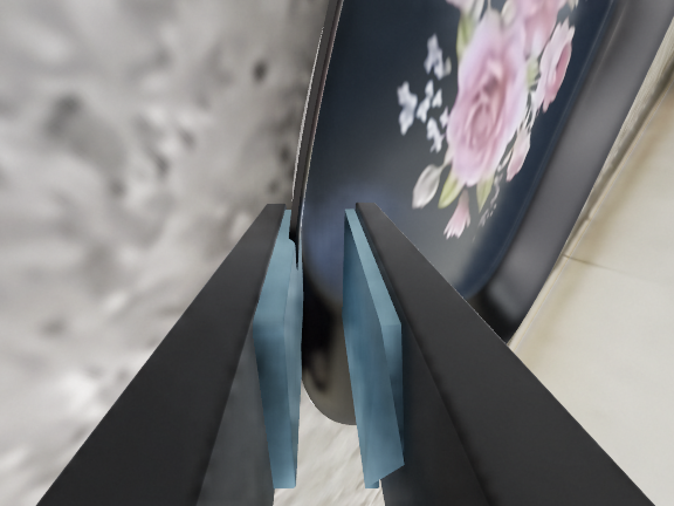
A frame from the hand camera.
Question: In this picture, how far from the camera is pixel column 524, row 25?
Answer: 11.8 centimetres

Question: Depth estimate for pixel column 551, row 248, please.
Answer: 19.2 centimetres

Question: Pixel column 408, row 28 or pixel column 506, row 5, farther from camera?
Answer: pixel column 506, row 5

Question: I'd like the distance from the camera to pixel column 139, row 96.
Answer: 4.8 centimetres

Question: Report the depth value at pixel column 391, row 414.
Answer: 3.0 centimetres

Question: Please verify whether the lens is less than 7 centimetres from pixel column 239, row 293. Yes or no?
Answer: yes

